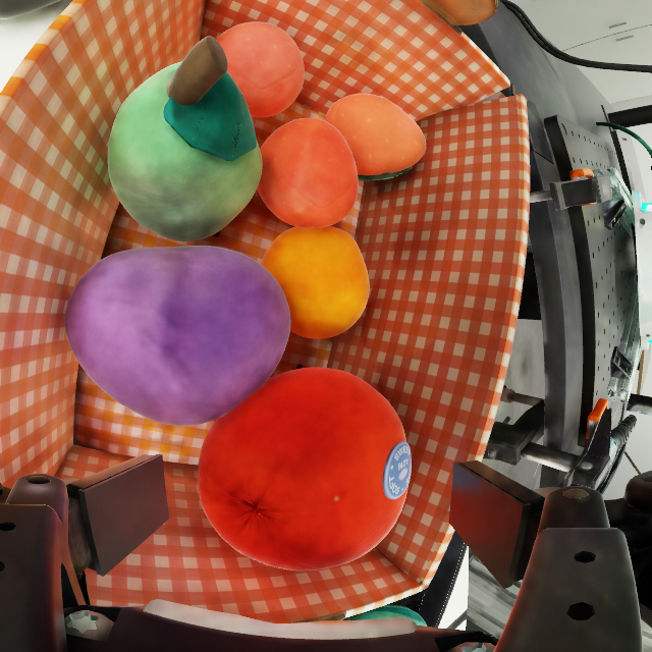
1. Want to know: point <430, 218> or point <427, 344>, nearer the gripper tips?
Point <427, 344>.
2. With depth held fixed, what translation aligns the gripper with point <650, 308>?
Right: 0.321 meters, then up: 0.084 meters.
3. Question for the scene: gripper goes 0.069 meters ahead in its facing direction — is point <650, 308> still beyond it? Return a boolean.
True
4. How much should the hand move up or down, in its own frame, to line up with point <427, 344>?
Up: 0.050 meters.
